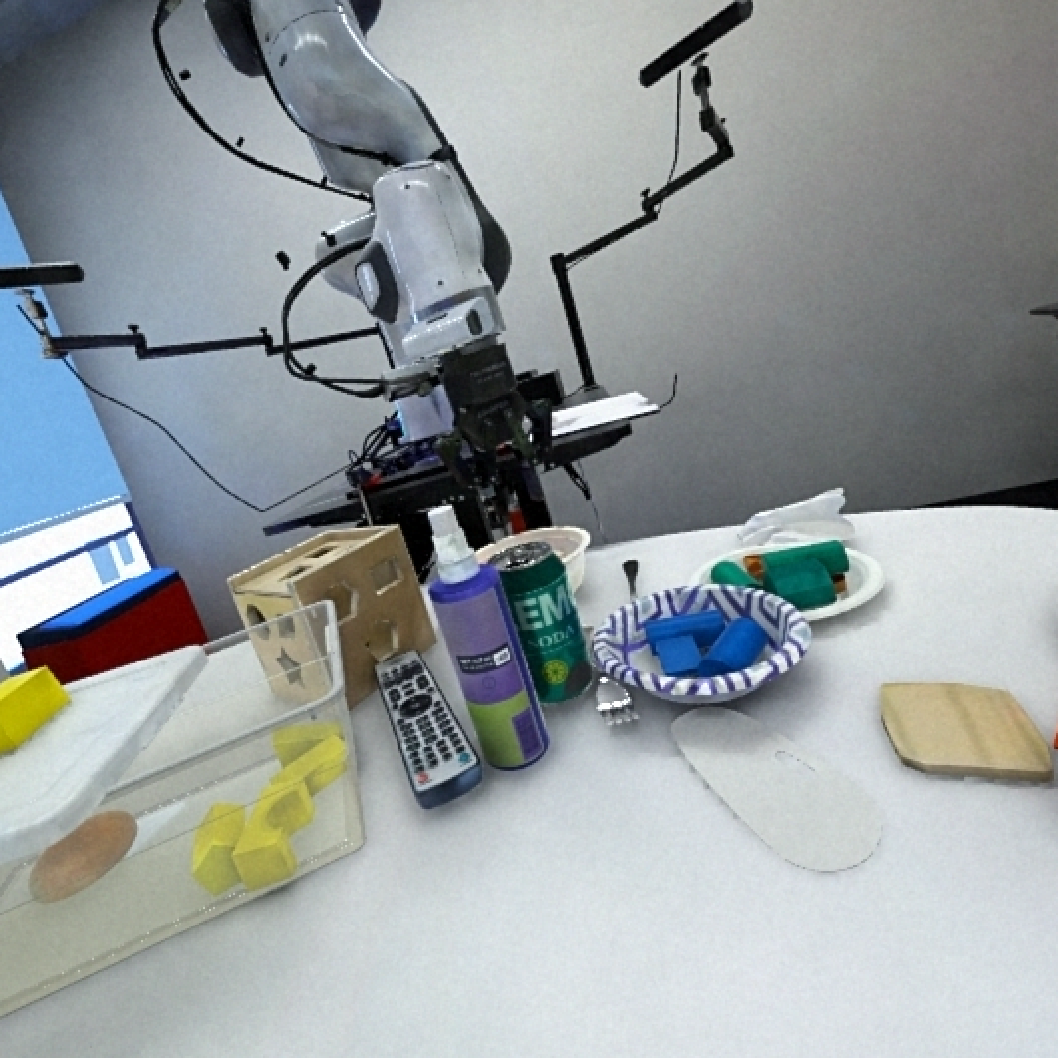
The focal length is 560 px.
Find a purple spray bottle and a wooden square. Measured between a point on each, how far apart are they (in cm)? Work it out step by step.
Purple spray bottle: at (465, 626), depth ≈ 36.5 cm
Wooden square: at (921, 730), depth ≈ 30.9 cm
Difference in the image plane ≈ 25.6 cm
Depth difference = 36.5 - 30.9 = 5.6 cm
Distance = sqrt(difference in the image plane^2 + depth difference^2) = sqrt(25.6^2 + 5.6^2) = 26.2 cm
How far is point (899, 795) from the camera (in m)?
0.284
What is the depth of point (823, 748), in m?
0.327
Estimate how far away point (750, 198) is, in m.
1.894
